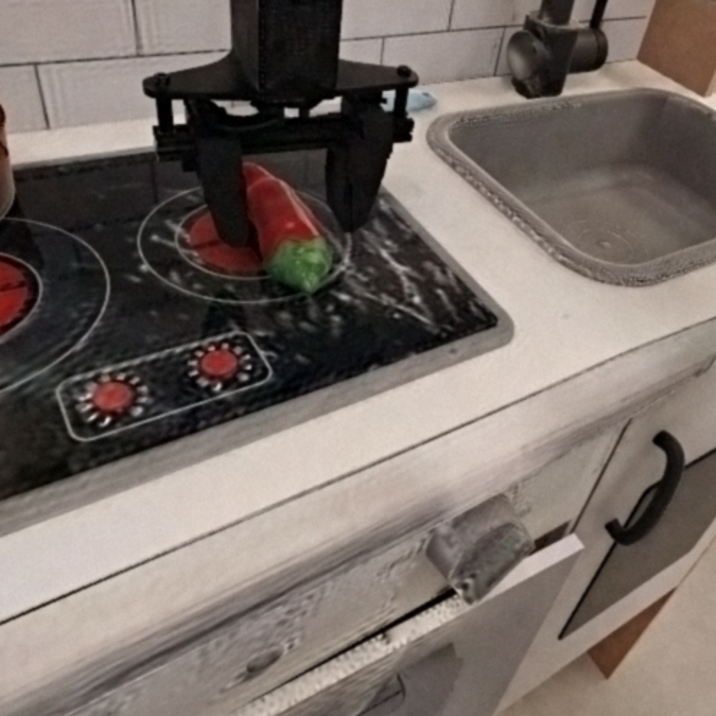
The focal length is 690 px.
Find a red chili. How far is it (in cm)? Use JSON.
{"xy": [270, 211], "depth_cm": 29.3}
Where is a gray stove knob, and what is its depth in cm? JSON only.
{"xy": [481, 540], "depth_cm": 26.6}
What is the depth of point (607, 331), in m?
0.31
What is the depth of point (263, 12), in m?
0.22
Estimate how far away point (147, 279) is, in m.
0.28
